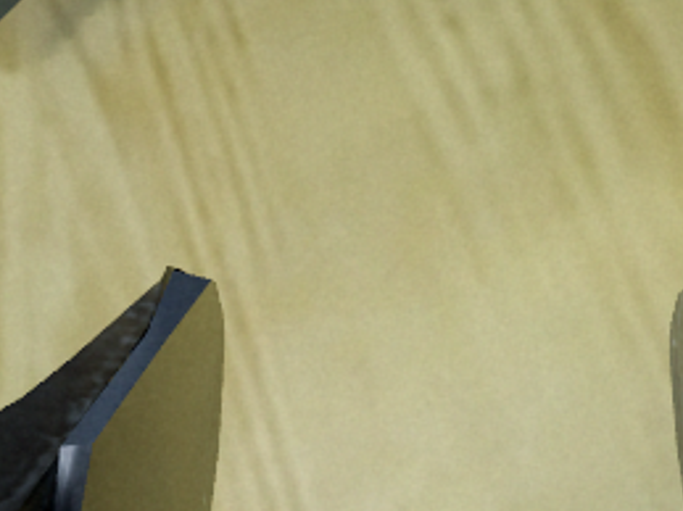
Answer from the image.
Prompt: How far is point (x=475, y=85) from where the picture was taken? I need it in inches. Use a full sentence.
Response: Looking through the camera, point (x=475, y=85) is about 11 inches away.

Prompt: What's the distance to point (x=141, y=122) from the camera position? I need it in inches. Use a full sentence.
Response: The distance from the camera to point (x=141, y=122) is 13 inches.

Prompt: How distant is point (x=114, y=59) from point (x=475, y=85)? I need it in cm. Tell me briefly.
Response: Straight-line distance, point (x=475, y=85) to point (x=114, y=59): 9 centimeters.

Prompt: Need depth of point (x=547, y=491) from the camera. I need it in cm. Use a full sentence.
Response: The range from the camera to point (x=547, y=491) is 25 centimeters.

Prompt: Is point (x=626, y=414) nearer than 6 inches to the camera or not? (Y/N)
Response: N

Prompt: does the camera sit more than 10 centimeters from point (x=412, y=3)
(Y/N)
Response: Y

